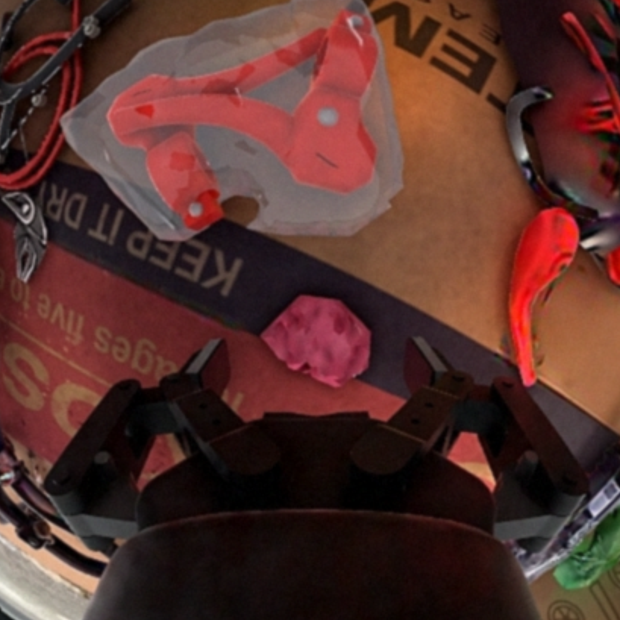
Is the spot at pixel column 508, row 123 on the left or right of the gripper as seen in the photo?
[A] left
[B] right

[B] right

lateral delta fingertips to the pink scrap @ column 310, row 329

4 mm to the left.

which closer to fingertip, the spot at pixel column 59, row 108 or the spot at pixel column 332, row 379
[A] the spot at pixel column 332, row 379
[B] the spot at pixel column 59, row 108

[A] the spot at pixel column 332, row 379

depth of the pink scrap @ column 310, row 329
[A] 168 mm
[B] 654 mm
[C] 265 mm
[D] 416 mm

[A] 168 mm

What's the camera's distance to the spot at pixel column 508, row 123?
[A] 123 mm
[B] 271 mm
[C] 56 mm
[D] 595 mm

[A] 123 mm

